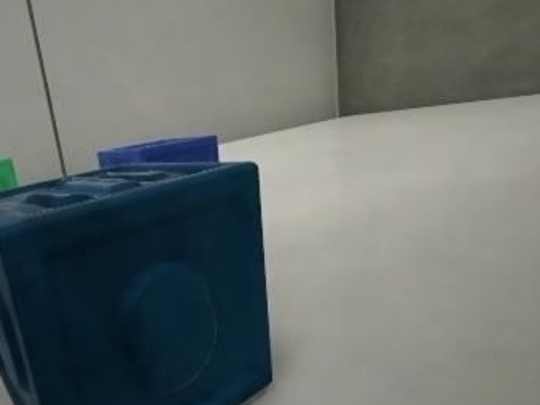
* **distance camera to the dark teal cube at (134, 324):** 2.3 inches
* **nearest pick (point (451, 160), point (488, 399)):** point (488, 399)
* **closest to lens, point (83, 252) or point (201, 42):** point (83, 252)
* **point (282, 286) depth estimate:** 5.8 inches
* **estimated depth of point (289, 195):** 11.8 inches
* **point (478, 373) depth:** 4.1 inches
